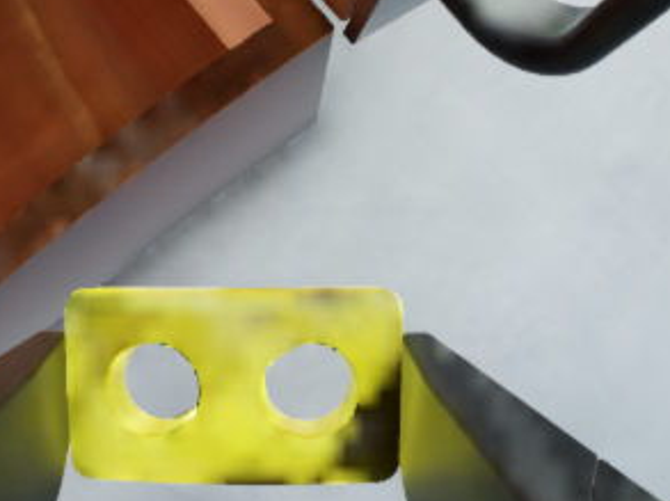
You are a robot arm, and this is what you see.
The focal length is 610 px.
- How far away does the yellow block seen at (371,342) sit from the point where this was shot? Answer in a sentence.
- The camera is separated from the yellow block seen at (371,342) by 7.7 cm.
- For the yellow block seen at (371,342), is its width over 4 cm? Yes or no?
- No
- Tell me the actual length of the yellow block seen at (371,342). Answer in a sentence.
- Physically, the yellow block seen at (371,342) is about 4.4 cm in length.
